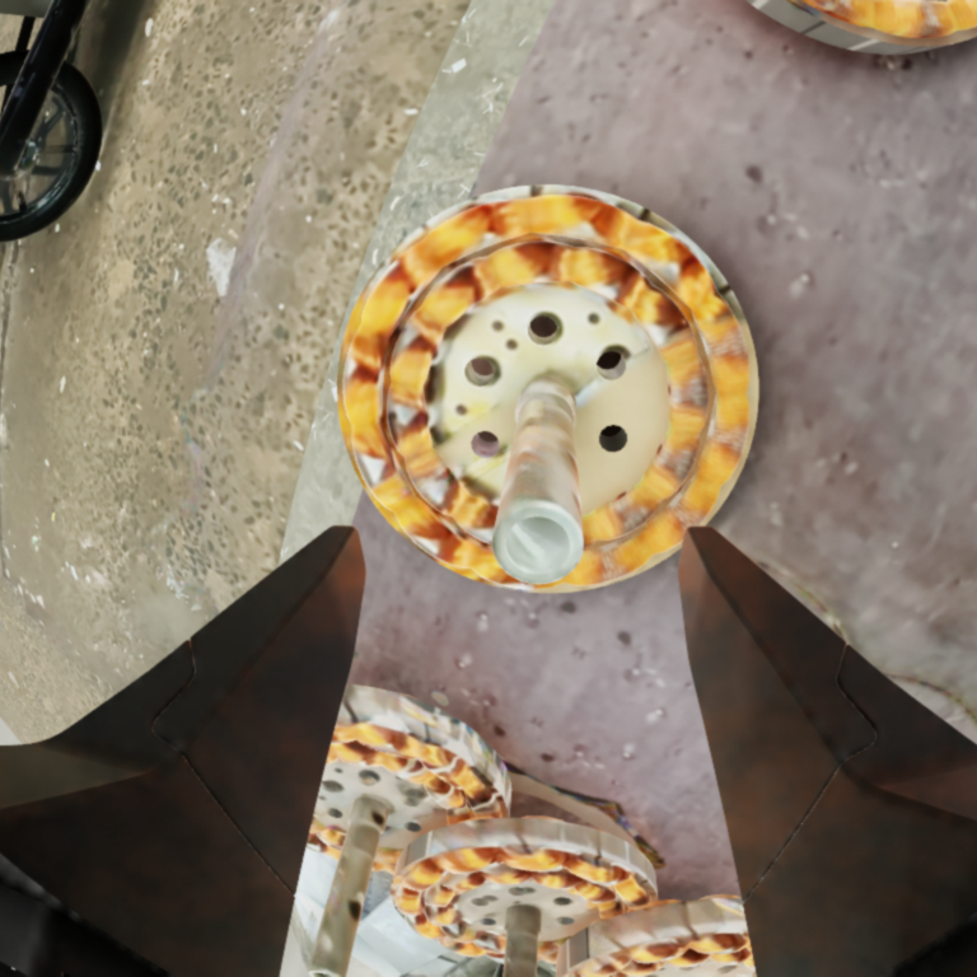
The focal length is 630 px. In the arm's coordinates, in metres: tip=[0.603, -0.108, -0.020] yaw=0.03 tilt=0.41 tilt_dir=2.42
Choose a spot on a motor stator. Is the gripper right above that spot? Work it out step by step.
Motor stator: pixel (482, 526)
Spot straight below the gripper: (559, 509)
Gap right in the picture ≈ -0.039 m
Gap up in the picture ≈ -0.027 m
Picture right, in the arm's axes = (cos(yaw), sin(yaw)) = (cos(0.03), sin(0.03)) = (1.000, 0.030)
Picture up, in the arm's axes = (-sin(yaw), cos(yaw)) = (-0.030, 1.000)
Move = gap right × picture right + gap up × picture up = -0.039 × (1.000, 0.030) + (-0.027) × (-0.030, 1.000) = (-0.038, -0.028) m
Target = tip + move = (0.603, -0.108) + (-0.038, -0.028) = (0.565, -0.136) m
Length of the move = √((-0.038)² + (-0.028)²) = 0.047 m
Lined up (within 0.02 m)? 0.047 ≥ 0.02, so no
